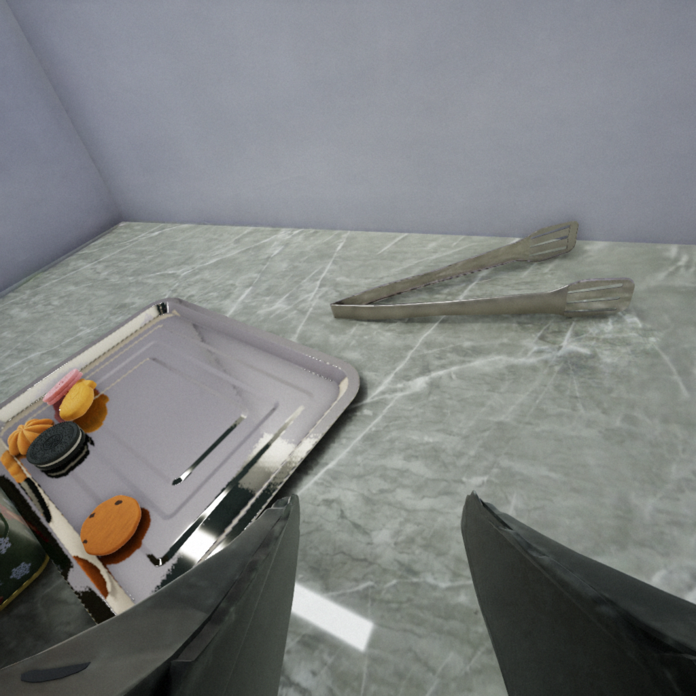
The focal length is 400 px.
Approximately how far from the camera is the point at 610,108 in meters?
0.386

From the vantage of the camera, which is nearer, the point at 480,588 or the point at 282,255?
the point at 480,588

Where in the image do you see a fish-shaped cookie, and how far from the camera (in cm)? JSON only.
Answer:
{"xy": [73, 398], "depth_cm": 40.0}

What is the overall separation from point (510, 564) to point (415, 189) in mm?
513

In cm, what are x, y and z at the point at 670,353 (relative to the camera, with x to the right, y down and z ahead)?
(27.0, 0.4, 33.1)

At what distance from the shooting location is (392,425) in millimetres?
330

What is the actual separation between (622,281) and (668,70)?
19.3 cm

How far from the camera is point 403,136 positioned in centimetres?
48.8

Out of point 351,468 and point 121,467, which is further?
point 121,467

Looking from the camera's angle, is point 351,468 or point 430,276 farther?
point 430,276

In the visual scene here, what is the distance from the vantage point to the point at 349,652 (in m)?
0.222

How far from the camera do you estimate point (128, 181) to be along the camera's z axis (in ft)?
2.514

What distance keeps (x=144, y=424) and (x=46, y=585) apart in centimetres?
13.9

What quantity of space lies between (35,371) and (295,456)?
0.394 m

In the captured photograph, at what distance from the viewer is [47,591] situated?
0.281 m

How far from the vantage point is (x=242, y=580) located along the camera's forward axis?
0.061 metres

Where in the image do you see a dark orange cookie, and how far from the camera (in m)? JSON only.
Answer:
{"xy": [115, 520], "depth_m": 0.298}

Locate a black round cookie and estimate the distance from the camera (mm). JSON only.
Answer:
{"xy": [67, 436], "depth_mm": 373}

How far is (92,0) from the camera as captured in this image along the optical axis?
55.8 cm

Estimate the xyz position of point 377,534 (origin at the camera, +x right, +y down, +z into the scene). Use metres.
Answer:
(0.020, 0.126, 0.267)
